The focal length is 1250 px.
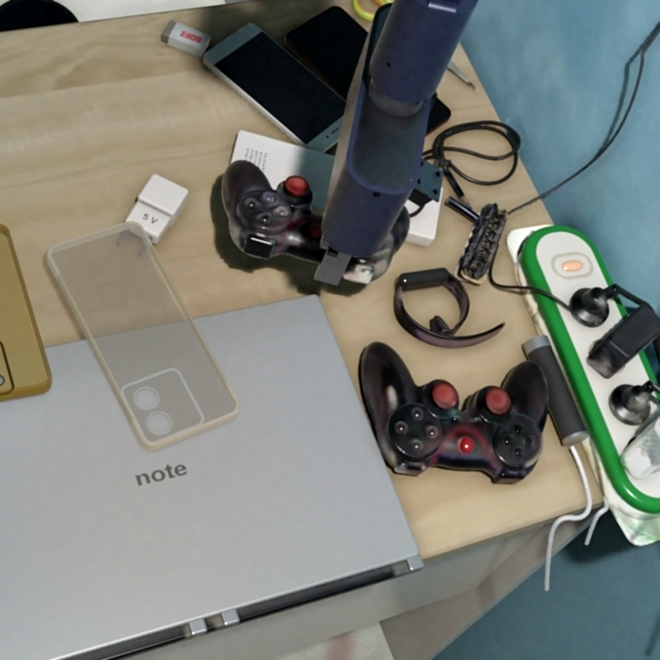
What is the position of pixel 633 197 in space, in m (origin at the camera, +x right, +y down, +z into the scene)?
(0.256, -0.112, 1.057)

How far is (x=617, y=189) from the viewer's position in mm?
1073

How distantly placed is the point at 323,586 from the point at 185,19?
1.809ft

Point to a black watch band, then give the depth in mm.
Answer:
(419, 330), 1033 mm

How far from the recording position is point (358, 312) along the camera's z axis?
1045 millimetres

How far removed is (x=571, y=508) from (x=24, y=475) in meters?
0.428

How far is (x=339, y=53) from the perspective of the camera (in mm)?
1167

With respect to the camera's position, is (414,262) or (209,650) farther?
(209,650)

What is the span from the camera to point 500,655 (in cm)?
146.5

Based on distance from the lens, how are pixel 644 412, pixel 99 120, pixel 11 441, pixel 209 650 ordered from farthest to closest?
pixel 209 650, pixel 99 120, pixel 644 412, pixel 11 441

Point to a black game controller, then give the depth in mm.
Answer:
(274, 225), 942 mm

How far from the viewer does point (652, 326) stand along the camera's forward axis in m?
1.012

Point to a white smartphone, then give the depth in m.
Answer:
(272, 66), 1.140 m

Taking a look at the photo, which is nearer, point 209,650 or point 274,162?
point 274,162

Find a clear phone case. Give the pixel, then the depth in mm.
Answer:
[149, 318], 969 mm

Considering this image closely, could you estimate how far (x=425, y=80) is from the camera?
30.64 inches

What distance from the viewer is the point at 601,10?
104.4 cm

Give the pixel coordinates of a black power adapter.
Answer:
(626, 348)

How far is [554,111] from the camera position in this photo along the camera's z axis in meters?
1.130

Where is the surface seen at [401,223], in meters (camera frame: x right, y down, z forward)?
(0.057, -0.085, 0.994)

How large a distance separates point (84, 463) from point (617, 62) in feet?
1.776

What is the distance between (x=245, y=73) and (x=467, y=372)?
340 mm
